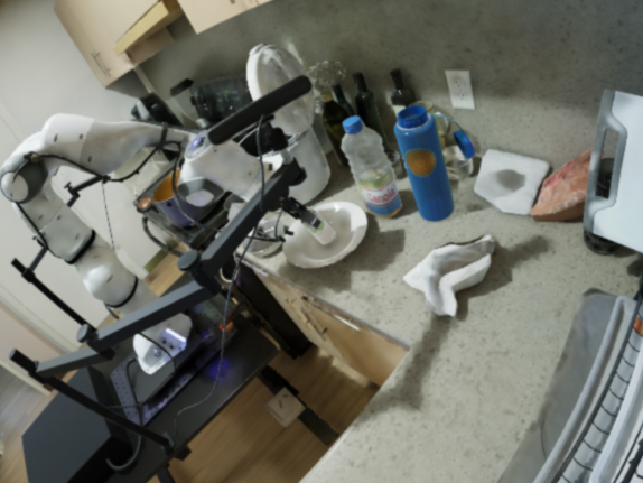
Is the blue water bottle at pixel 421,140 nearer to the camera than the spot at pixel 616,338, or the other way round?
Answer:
The spot at pixel 616,338.
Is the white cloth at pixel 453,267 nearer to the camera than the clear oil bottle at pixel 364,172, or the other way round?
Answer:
The white cloth.
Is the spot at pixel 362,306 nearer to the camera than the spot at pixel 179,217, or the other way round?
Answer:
The spot at pixel 362,306.
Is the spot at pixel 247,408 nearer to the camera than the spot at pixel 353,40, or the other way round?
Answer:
The spot at pixel 353,40.
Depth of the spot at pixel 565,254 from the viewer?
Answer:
635 mm.
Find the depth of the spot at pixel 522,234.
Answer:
716 mm.
